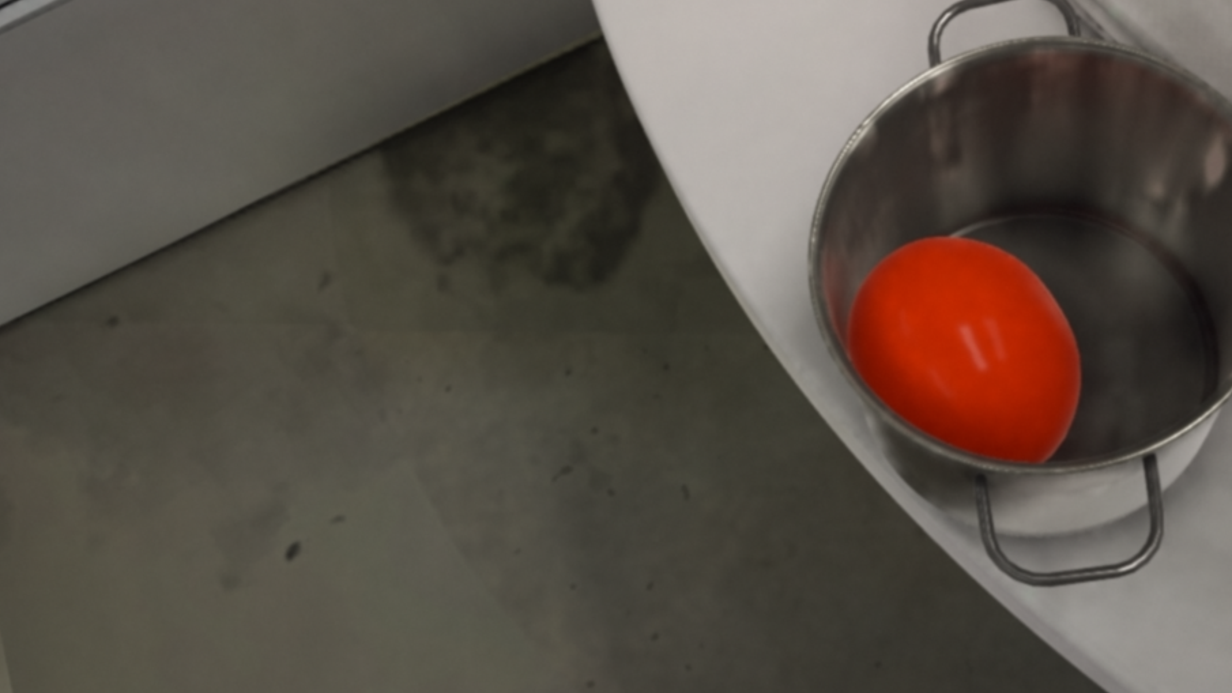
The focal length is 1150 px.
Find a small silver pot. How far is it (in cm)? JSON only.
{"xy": [1194, 217], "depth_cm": 26.6}
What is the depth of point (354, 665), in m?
1.050
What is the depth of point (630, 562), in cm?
103.2
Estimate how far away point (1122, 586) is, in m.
0.272
